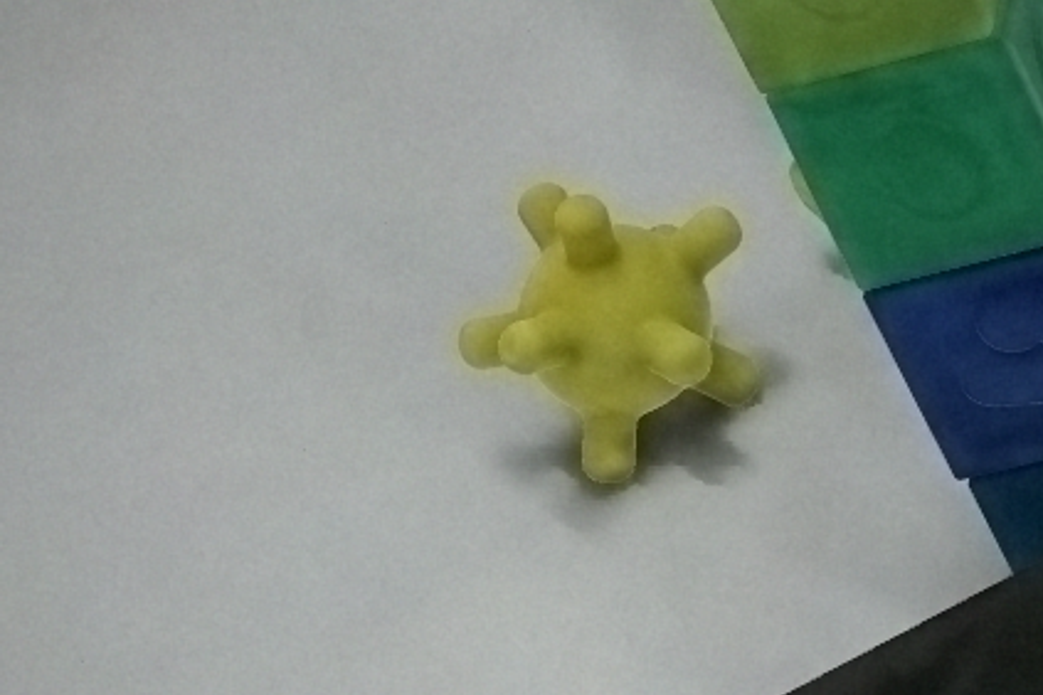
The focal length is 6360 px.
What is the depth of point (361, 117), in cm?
176.3
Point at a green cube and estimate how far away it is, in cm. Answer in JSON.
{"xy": [997, 154], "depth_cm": 134.9}
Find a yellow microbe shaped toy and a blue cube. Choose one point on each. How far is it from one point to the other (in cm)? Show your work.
Yellow microbe shaped toy: at (605, 316), depth ≈ 153.6 cm
Blue cube: at (1031, 346), depth ≈ 137.9 cm
Gap across the image ≈ 10.9 cm
Depth gap = 153.6 - 137.9 = 15.7 cm
Distance = √(gap across the image² + depth gap²) = √(10.9² + 15.7²) = 19.1 cm
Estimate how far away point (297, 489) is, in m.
1.618
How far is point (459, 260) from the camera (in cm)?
167.9
